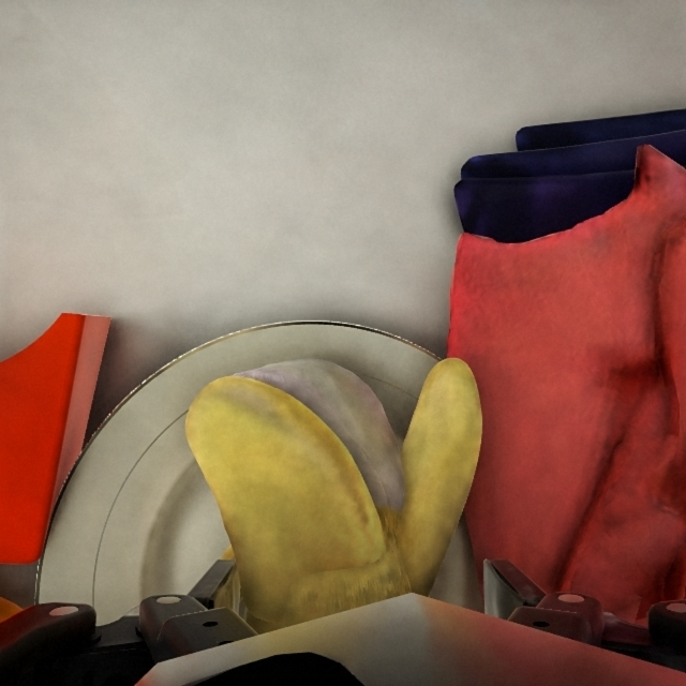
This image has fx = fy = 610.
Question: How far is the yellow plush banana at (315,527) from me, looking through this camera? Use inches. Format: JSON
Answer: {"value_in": 5.6}

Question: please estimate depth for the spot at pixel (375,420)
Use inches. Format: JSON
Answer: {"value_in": 6.5}

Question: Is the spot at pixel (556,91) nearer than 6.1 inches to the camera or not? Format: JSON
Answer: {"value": false}

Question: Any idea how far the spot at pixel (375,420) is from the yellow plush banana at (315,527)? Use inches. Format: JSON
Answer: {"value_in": 1.4}

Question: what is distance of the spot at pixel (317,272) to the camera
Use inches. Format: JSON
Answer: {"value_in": 8.2}

